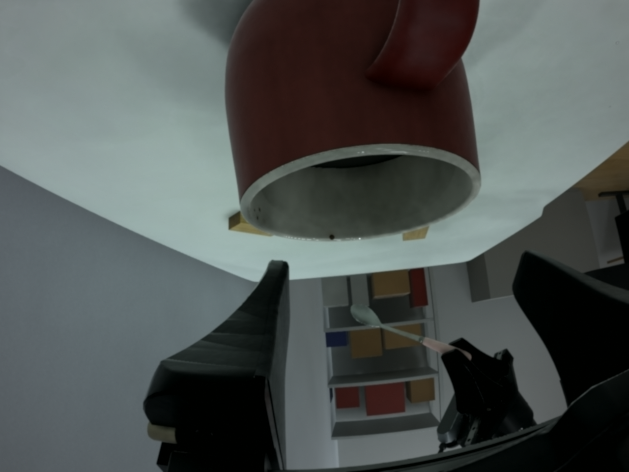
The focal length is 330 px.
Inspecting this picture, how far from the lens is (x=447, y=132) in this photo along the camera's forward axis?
71 millimetres

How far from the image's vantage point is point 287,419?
1.031 m

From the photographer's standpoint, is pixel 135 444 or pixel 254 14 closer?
pixel 254 14

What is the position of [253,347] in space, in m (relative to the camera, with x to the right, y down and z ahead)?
(-0.012, 0.022, 0.063)

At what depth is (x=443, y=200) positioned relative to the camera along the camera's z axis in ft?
0.381

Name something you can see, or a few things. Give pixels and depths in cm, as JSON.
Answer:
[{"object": "red cup", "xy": [391, 112], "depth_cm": 6.7}, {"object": "spoon", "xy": [360, 312], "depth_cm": 36.7}]

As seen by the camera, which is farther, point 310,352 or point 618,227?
point 310,352

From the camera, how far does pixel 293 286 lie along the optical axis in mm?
1432

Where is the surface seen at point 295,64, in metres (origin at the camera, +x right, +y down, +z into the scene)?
(-0.005, -0.042, 0.072)

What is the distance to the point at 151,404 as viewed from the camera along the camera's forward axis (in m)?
0.047

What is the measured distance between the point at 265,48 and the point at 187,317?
512 millimetres

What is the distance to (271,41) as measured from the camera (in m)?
0.076

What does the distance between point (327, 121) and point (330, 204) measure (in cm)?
7.4

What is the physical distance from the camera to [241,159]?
0.087 m

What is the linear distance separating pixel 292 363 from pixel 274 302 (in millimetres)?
1241

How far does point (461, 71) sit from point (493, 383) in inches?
12.09

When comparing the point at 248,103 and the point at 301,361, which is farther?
the point at 301,361

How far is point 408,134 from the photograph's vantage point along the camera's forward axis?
67 mm
